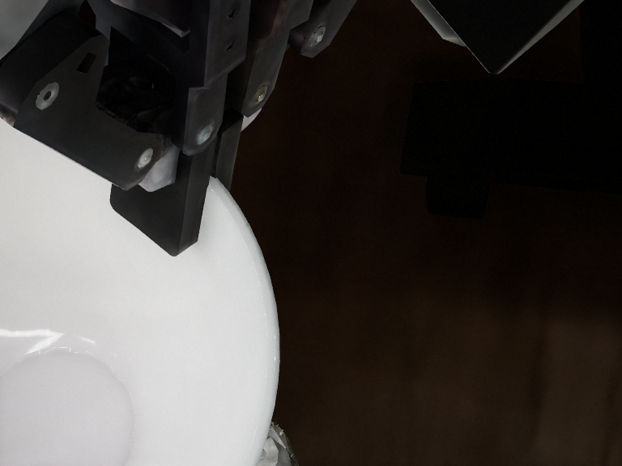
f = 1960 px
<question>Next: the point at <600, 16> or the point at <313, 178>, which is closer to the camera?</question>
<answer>The point at <600, 16>.</answer>
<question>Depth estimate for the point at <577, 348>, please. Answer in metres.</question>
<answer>1.50 meters.</answer>
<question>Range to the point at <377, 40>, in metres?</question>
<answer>1.63 meters.</answer>
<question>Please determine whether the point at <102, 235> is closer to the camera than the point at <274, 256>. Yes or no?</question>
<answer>Yes.</answer>
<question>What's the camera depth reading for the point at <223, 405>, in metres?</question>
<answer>0.43 meters.</answer>
